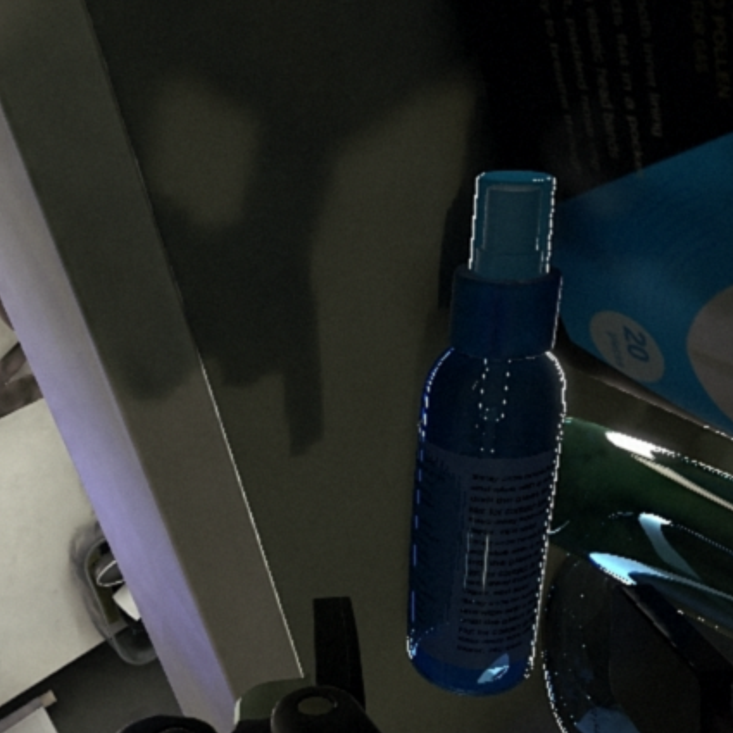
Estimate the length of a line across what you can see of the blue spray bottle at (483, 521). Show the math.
Real span ≈ 3.2 cm
Edge pixels: (412, 514), (550, 528)
Span in the image = sqrt((550 - 412)^2 + (528 - 514)^2) = 139 px
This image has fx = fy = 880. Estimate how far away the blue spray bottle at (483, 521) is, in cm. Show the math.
Depth = focal length * real span / span in the image = 880 * 3.2 / 139 = 20.3 cm
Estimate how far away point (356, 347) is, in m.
0.20
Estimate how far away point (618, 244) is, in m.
0.19
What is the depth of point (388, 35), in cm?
17.5
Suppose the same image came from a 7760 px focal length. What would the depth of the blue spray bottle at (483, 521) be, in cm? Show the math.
Depth = focal length * real span / span in the image = 7760 * 3.2 / 139 = 178.6 cm
